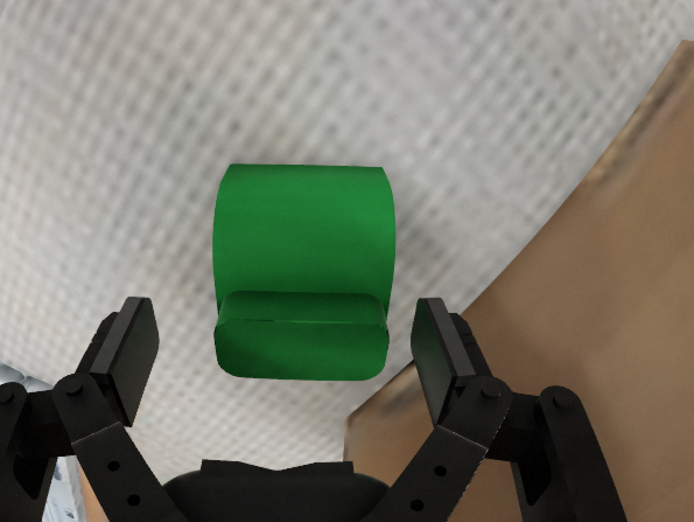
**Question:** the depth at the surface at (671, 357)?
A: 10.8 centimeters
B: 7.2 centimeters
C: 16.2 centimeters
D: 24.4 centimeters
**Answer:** A: 10.8 centimeters

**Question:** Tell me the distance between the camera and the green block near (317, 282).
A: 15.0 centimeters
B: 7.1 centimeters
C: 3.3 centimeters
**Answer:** A: 15.0 centimeters

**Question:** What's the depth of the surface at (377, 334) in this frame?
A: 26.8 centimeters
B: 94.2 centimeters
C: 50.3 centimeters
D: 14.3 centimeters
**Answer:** D: 14.3 centimeters

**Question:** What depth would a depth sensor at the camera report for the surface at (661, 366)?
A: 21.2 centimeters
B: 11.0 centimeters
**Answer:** B: 11.0 centimeters

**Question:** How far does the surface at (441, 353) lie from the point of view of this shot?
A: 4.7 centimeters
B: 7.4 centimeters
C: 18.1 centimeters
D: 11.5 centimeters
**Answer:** D: 11.5 centimeters

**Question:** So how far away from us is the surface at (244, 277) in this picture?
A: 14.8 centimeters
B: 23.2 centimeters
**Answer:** A: 14.8 centimeters

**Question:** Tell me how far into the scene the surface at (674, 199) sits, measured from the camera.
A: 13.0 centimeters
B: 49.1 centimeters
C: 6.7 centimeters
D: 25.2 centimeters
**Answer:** A: 13.0 centimeters

